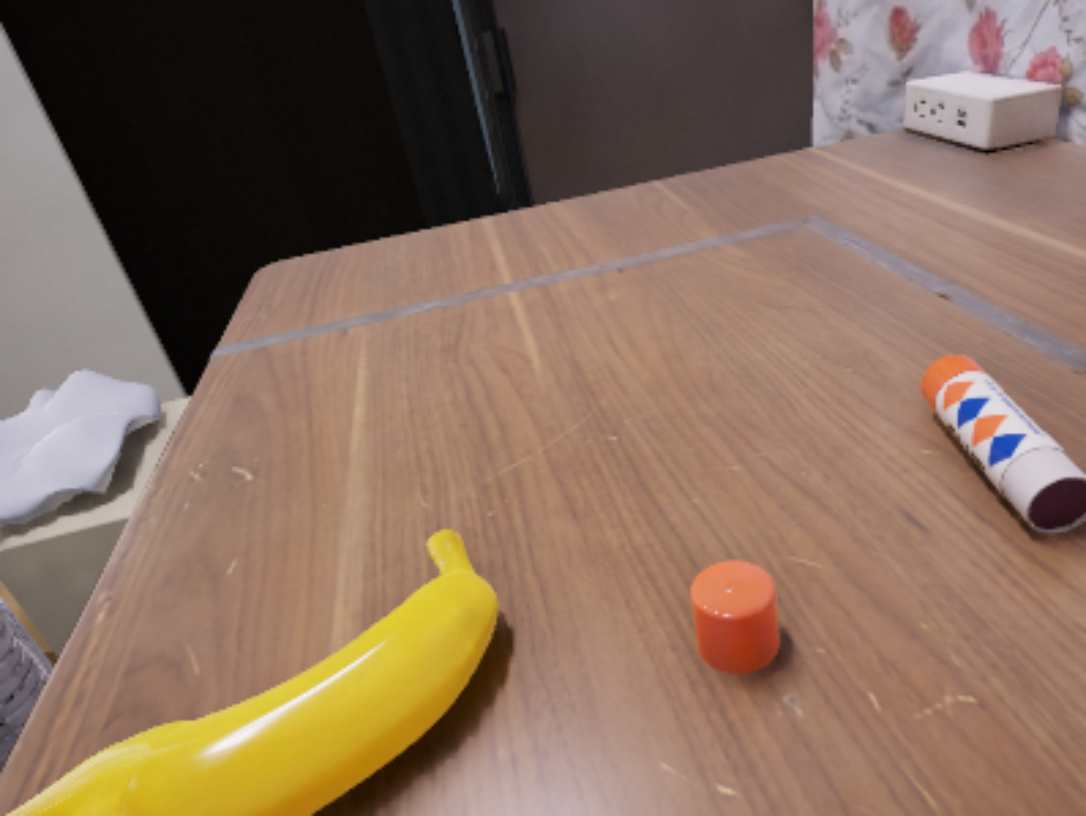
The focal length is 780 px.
Question: Does the orange cylinder located at (x=735, y=629) fit in 4.3 cm of space side to side? Yes or no?
Answer: yes

Question: From this photo, how wide is the glue stick located at (x=1057, y=500)? [cm]
Answer: approximately 2.6 cm

Question: the depth at the orange cylinder located at (x=735, y=629)? [cm]
Answer: approximately 24.1 cm

